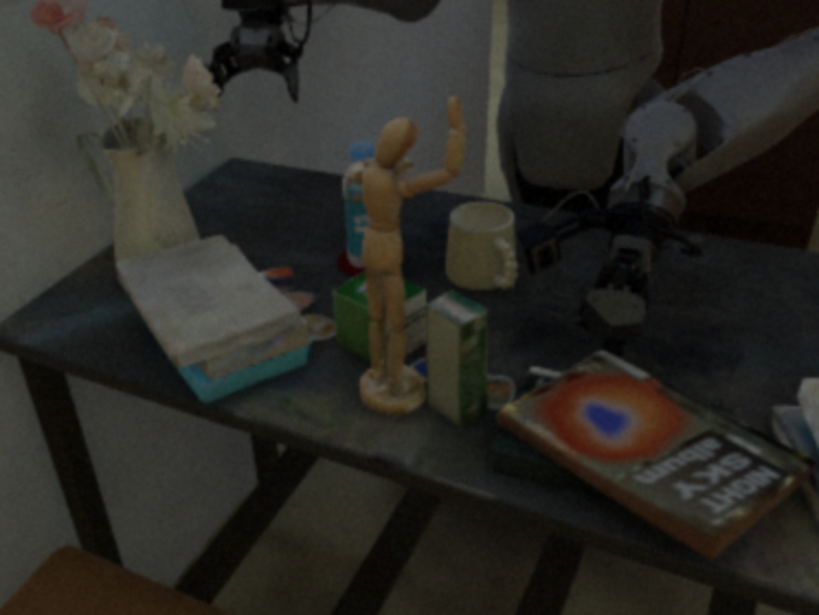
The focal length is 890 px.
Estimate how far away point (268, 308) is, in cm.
102.0
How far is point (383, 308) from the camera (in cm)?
93.0
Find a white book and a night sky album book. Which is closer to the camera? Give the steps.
White book: at (207, 284), depth ≈ 107.6 cm
Night sky album book: at (633, 431), depth ≈ 84.5 cm
Comparison: 84.5 < 107.6
Answer: night sky album book
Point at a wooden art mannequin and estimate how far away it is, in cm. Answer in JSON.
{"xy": [378, 181], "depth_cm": 82.0}
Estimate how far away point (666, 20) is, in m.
2.371
